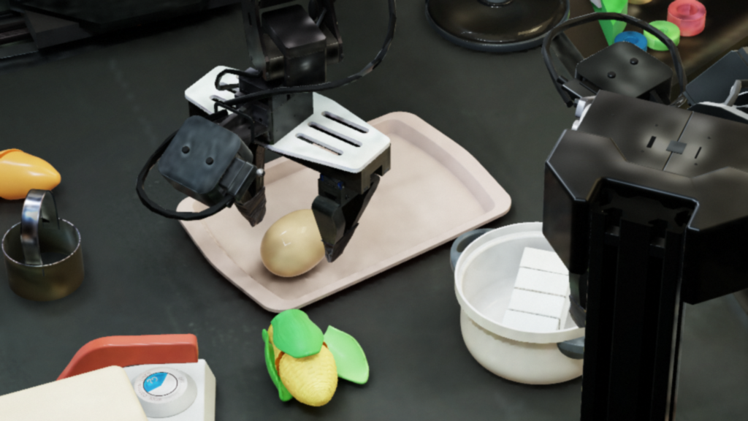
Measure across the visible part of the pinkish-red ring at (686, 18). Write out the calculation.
Physical span ≈ 3.7 cm
Opposite edges: (667, 18), (705, 18)
Apparent span = 705 - 667 = 38 px
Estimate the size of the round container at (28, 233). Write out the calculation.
Physical span ≈ 8.2 cm
Opposite edges: (32, 188), (50, 300)
Apparent span = √((50 - 32)² + (300 - 188)²) = 113 px
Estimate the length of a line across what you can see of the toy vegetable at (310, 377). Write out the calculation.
Physical span ≈ 3.7 cm
Opposite edges: (283, 383), (337, 372)
Apparent span = √((337 - 283)² + (383 - 372)²) = 55 px
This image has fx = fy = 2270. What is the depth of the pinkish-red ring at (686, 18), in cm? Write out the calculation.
Distance = focal length × physical span / apparent span = 2270 × 3.7 / 38 = 221.0 cm
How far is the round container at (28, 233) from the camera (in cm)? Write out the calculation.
Distance = focal length × physical span / apparent span = 2270 × 8.2 / 113 = 164.7 cm
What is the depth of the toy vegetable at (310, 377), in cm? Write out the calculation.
Distance = focal length × physical span / apparent span = 2270 × 3.7 / 55 = 152.7 cm
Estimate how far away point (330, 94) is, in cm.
181.1
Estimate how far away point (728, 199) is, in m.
0.95
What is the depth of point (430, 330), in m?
1.59
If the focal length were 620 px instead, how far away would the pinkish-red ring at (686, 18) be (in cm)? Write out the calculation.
Distance = focal length × physical span / apparent span = 620 × 3.7 / 38 = 60.4 cm
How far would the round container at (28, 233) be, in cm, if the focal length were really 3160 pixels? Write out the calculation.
Distance = focal length × physical span / apparent span = 3160 × 8.2 / 113 = 229.3 cm
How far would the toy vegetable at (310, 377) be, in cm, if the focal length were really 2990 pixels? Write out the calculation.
Distance = focal length × physical span / apparent span = 2990 × 3.7 / 55 = 201.1 cm
